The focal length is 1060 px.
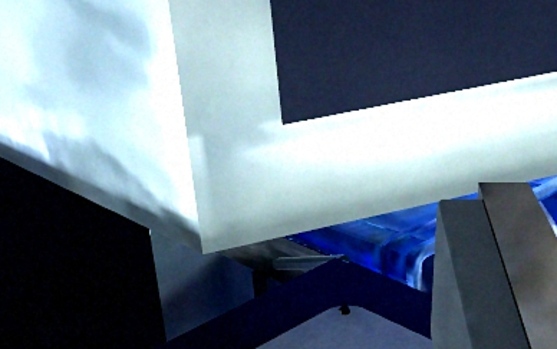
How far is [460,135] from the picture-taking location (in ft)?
0.56

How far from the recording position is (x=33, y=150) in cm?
19.8

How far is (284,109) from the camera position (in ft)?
0.52

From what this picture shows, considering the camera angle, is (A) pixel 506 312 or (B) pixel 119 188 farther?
(B) pixel 119 188

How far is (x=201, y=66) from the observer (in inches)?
6.01

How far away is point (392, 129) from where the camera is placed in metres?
0.17

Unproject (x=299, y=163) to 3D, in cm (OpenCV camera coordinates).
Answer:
(0.3, -0.2, 16.3)

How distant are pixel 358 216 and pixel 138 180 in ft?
0.12

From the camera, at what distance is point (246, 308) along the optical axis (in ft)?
1.78

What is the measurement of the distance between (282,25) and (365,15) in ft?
0.04

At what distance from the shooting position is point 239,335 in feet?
1.70

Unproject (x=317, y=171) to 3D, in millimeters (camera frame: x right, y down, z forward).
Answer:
(6, 0, 164)

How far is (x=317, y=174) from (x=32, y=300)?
30.94 inches

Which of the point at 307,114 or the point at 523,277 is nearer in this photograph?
the point at 523,277

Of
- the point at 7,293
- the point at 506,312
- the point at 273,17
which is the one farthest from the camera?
the point at 7,293

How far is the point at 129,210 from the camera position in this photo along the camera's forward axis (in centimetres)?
17.7

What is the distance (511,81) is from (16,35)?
3.37 inches

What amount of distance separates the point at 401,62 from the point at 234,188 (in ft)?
0.10

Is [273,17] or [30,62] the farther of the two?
[30,62]

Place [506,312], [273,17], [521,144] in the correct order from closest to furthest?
[506,312], [273,17], [521,144]

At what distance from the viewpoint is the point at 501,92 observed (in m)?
0.17

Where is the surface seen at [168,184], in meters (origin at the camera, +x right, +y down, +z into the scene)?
(-0.017, 0.002, 0.164)

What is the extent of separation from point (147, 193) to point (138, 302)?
83.2 centimetres
